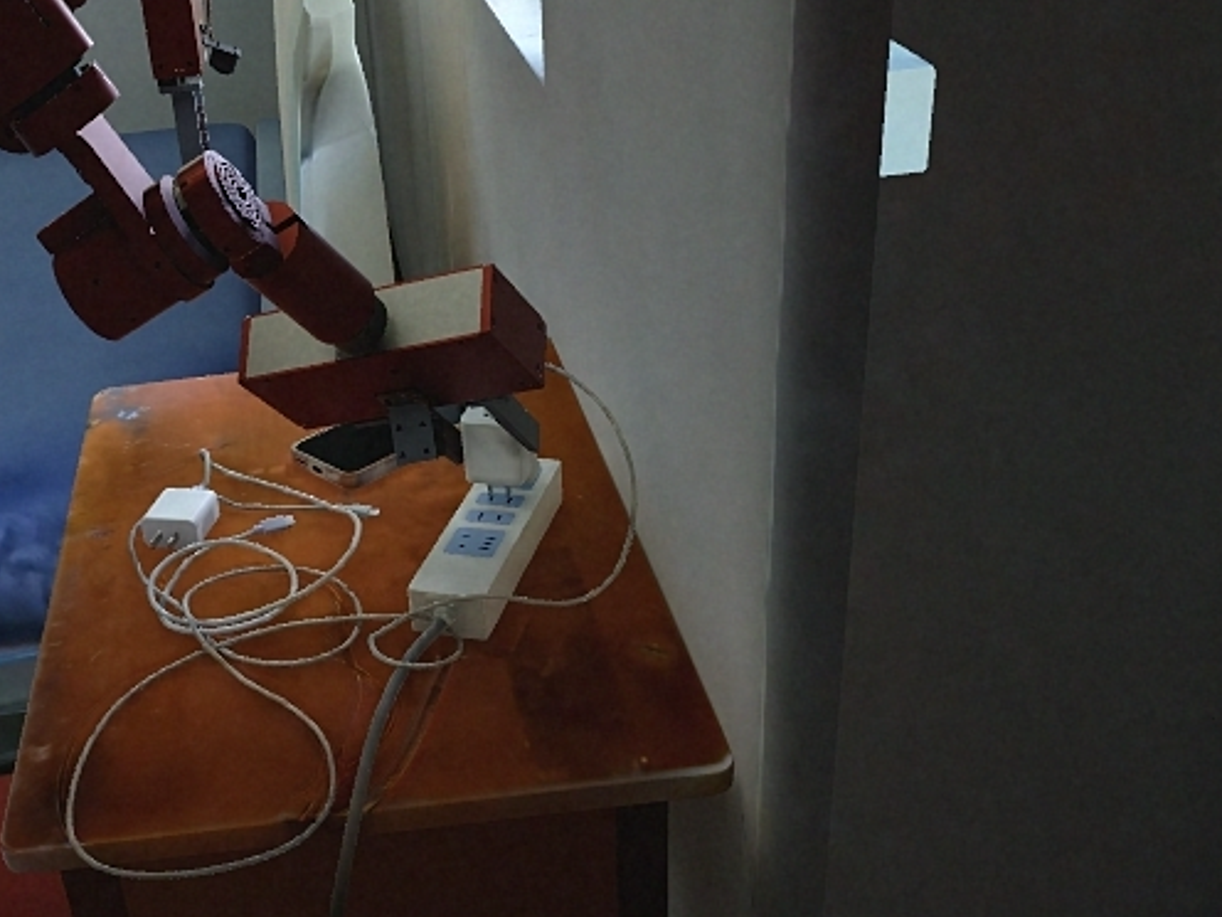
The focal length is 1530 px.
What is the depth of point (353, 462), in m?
1.135
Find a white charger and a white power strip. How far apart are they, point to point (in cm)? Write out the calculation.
White charger: pixel (188, 518), depth ≈ 105.7 cm
White power strip: pixel (464, 563), depth ≈ 96.4 cm
Offset across the image ≈ 19.2 cm
Depth offset = 105.7 − 96.4 = 9.3 cm
Distance = √(offset across the image² + depth offset²) = √(19.2² + 9.3²) = 21.3 cm
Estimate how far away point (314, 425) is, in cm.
93.9
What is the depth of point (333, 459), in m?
1.141
